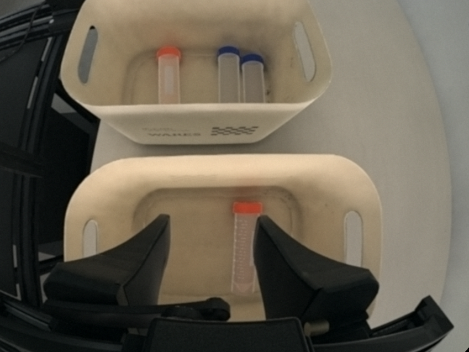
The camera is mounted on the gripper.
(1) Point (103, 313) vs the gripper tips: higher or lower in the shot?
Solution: lower
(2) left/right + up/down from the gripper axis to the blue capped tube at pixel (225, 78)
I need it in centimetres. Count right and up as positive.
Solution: 1.6, 8.5
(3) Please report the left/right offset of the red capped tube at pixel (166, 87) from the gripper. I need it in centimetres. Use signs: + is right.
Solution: -6.2
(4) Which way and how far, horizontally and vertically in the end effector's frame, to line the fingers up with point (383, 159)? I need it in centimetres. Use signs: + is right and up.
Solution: 28.7, -2.6
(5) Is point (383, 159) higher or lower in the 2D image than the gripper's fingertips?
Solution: higher
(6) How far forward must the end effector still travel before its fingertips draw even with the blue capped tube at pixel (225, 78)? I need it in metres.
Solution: 0.213
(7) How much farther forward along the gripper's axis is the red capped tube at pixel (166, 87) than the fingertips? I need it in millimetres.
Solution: 201
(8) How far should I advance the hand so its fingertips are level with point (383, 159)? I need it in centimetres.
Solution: 20.2
